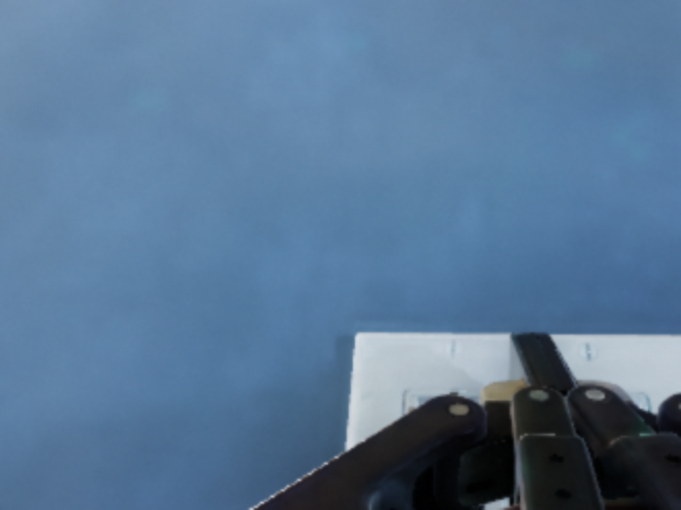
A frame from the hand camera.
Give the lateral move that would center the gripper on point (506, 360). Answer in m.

left by 0.003 m

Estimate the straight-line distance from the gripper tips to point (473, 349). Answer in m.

approx. 0.025 m

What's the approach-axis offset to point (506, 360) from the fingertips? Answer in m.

approx. 0.017 m

